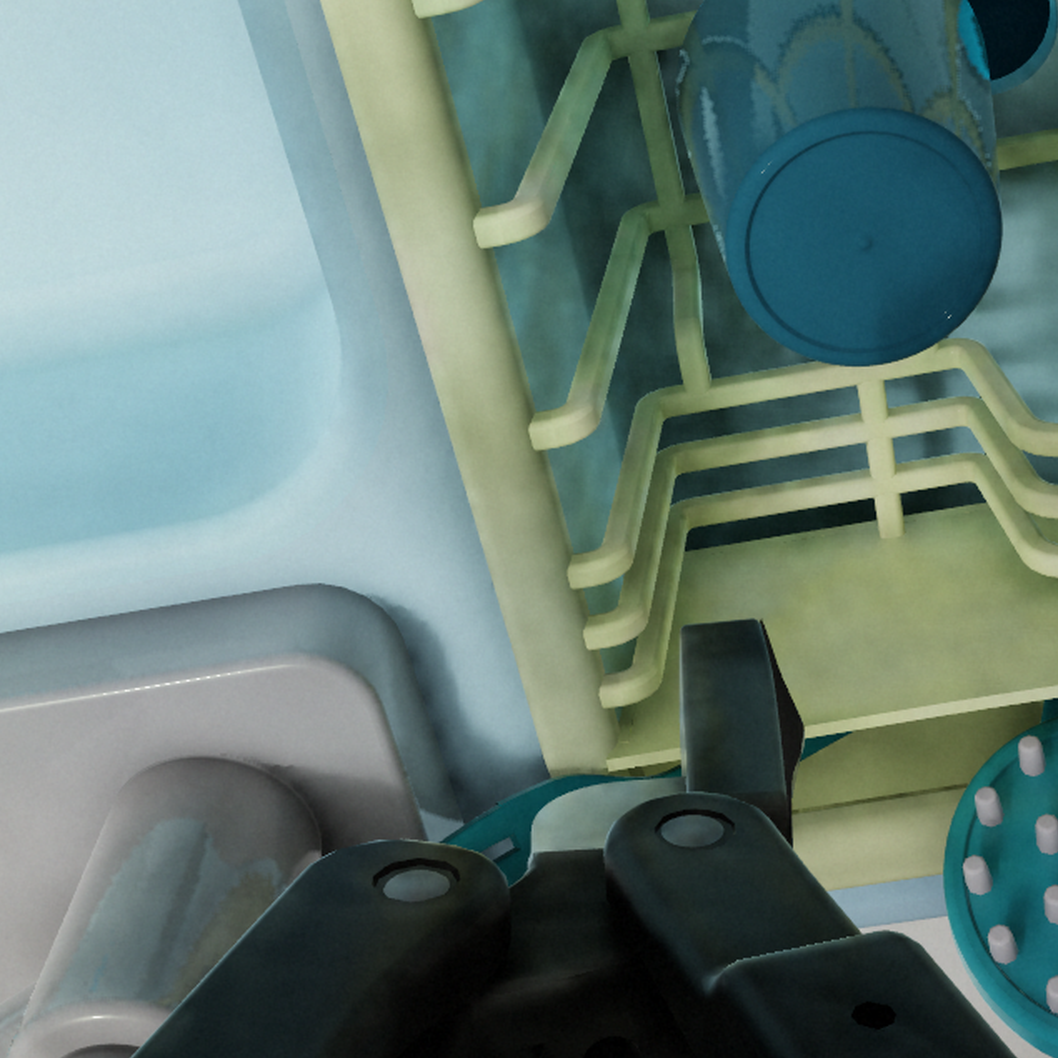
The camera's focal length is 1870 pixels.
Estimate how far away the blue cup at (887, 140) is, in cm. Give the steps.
Physical size ≈ 3.5 cm
Endpoints: (694, 173), (994, 123)
Size in pixels = √((994 - 694)² + (173 - 123)²) = 304 px
Distance from the camera = focal length · physical size / size in pixels = 1870 · 3.5 / 304 = 21.5 cm
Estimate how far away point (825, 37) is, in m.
0.21
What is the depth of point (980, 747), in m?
0.25
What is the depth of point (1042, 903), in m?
0.22
